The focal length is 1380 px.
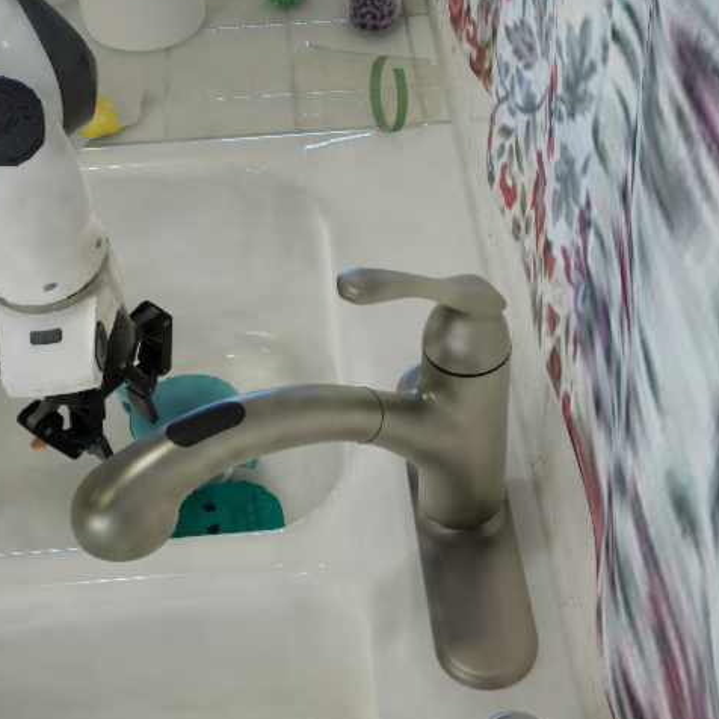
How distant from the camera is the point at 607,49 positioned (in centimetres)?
45.5

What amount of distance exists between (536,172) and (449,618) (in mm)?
357

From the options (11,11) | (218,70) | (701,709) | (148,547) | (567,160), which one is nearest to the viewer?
(701,709)

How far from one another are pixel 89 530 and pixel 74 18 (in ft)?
2.515

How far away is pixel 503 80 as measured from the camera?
1.980ft

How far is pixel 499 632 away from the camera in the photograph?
2.716 ft

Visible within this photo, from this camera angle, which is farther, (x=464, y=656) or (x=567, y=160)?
(x=464, y=656)

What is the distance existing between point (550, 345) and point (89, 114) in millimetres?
526

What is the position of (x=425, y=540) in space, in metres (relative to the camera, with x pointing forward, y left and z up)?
(0.879, -0.042, -0.115)

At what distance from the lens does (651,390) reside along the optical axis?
39.7cm

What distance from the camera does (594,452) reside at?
497mm

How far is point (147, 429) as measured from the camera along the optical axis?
3.865 feet

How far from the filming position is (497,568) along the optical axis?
86.0 centimetres

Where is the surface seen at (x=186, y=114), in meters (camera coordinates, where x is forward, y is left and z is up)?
(1.209, 0.151, 0.214)

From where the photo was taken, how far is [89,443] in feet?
3.508

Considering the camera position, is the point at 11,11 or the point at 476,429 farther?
the point at 11,11

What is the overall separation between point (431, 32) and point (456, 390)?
0.600 metres
